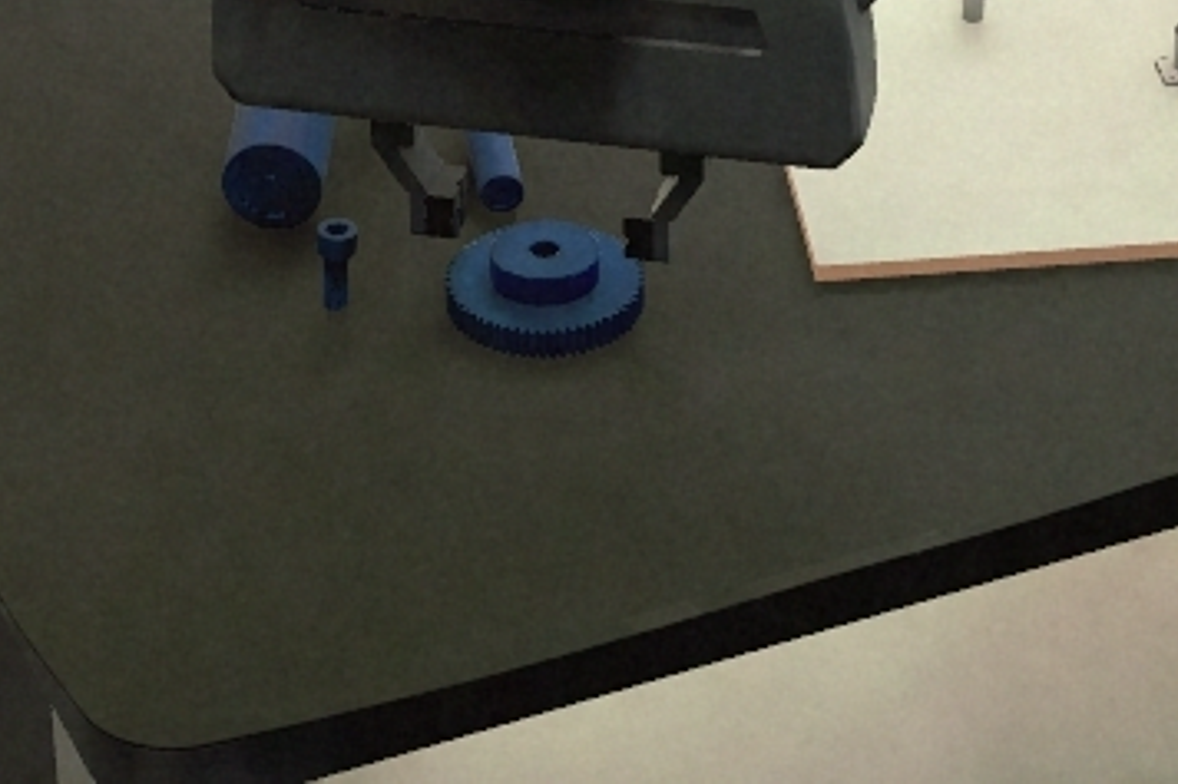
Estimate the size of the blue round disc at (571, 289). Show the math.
Physical size ≈ 6.3 cm
Edges: (443, 289), (645, 289)
Size in pixels = 645 − 443 = 202 px
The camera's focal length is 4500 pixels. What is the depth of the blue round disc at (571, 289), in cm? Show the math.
Depth = focal length × physical size / size in pixels = 4500 × 6.3 / 202 = 140.3 cm
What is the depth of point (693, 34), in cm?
132.7
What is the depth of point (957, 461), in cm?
133.2
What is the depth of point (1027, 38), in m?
1.526
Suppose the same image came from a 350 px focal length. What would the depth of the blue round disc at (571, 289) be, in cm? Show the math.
Depth = focal length × physical size / size in pixels = 350 × 6.3 / 202 = 10.9 cm
